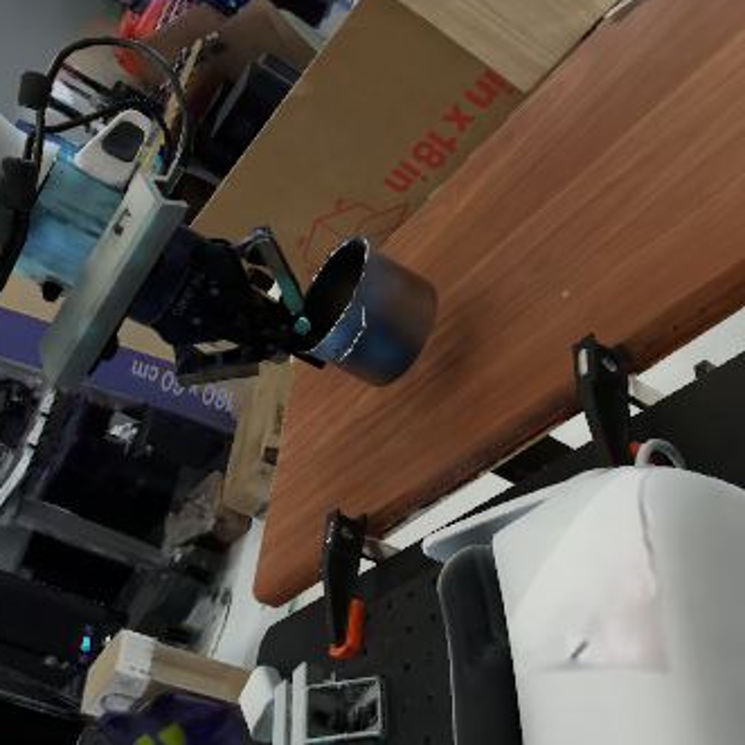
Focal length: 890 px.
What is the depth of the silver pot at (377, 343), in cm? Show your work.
Real size ≈ 8.6 cm
Edges: (340, 368), (394, 261)
Apparent size = √((394 - 340)² + (368 - 261)²) = 120 px
Depth = focal length × real size / apparent size = 890 × 8.6 / 120 = 63.8 cm
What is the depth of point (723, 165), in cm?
51.5
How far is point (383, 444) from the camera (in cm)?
72.0
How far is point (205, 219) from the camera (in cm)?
92.5
